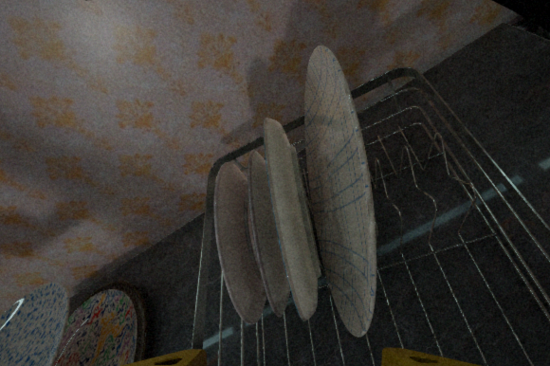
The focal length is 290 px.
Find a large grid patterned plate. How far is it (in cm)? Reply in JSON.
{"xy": [335, 106], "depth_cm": 24.7}
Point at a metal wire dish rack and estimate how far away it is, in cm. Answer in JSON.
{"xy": [368, 86], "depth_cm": 36.0}
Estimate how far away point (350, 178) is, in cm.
22.4
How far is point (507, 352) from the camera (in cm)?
25.0
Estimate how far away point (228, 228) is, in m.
0.265
